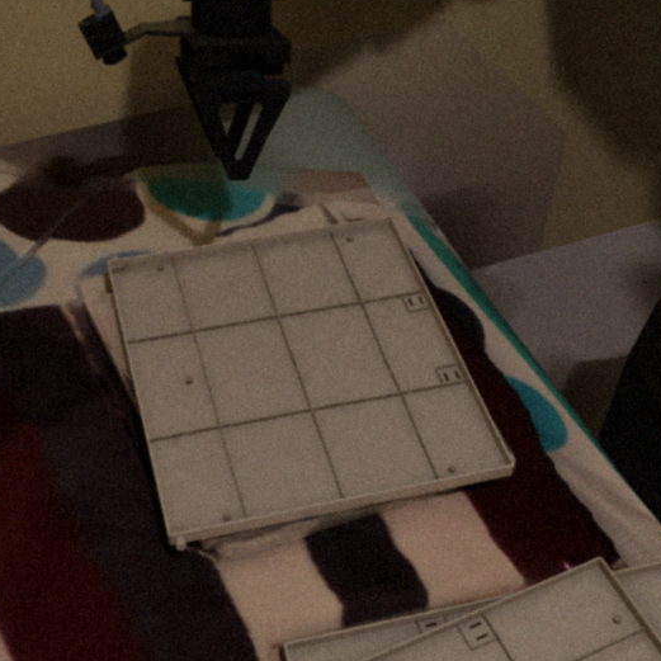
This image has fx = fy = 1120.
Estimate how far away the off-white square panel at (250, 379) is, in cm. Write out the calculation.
Real size ≈ 24.7 cm
Endpoints: (138, 405), (450, 335)
Apparent size = √((450 − 138)² + (405 − 335)²) = 320 px
Depth = focal length × real size ÷ apparent size = 1120 × 24.7 ÷ 320 = 86.5 cm
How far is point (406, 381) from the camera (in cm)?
84.0
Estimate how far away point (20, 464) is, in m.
0.80
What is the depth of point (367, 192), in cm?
103.0
